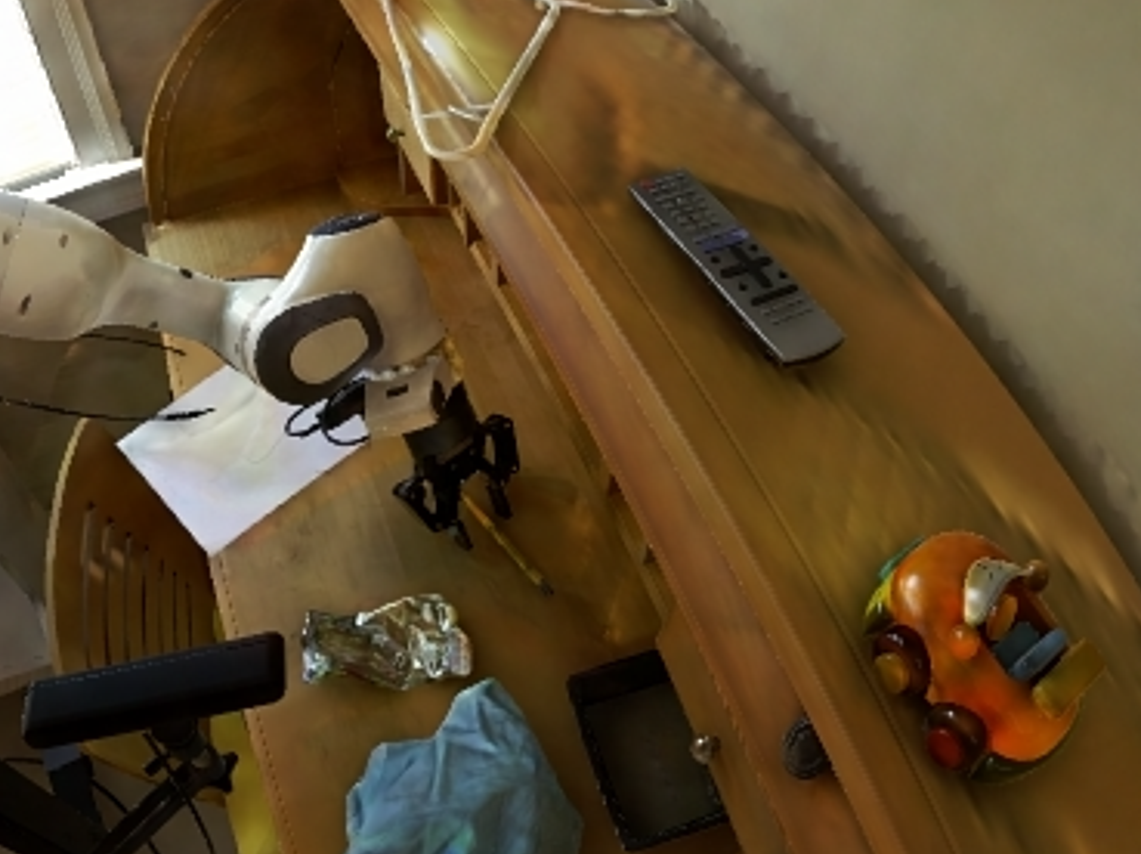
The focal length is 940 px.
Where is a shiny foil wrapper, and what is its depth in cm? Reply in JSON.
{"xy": [418, 629], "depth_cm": 90.9}
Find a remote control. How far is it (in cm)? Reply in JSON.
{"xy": [774, 317], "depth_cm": 51.8}
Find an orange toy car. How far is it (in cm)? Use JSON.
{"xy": [932, 635], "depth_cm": 39.7}
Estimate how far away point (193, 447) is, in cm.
105.1
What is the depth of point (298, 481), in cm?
101.8
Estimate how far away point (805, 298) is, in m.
0.523
